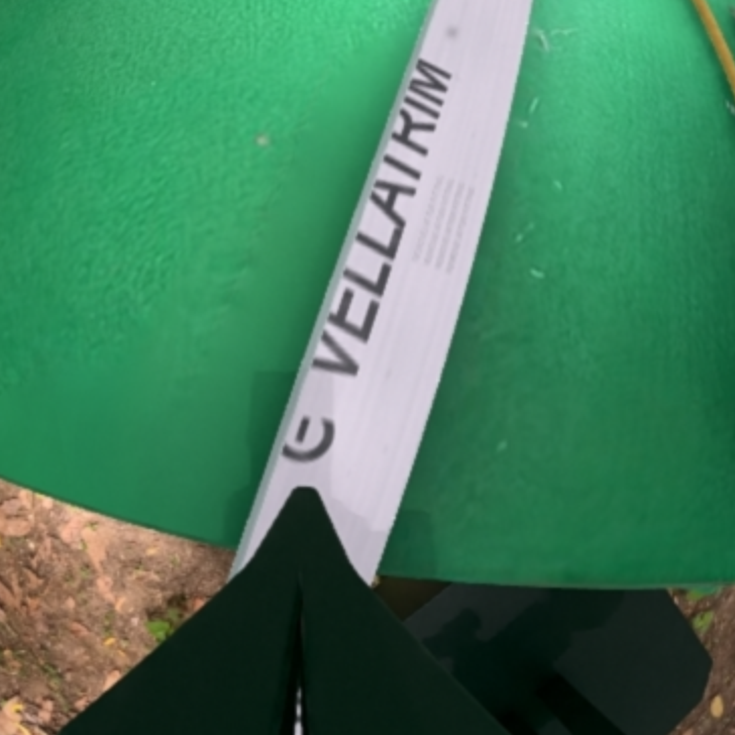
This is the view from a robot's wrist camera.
What depth does the camera see the long white trim profile at x=425, y=196 at? I need it in inches. Answer: approx. 6.2 inches
Using depth, how far is pixel x=394, y=360 from the long white trim profile at x=425, y=196? I need it in inches. Answer: approx. 2.0 inches
Tell me: pixel x=394, y=360 or pixel x=600, y=604, which is nearer the camera? Answer: pixel x=394, y=360
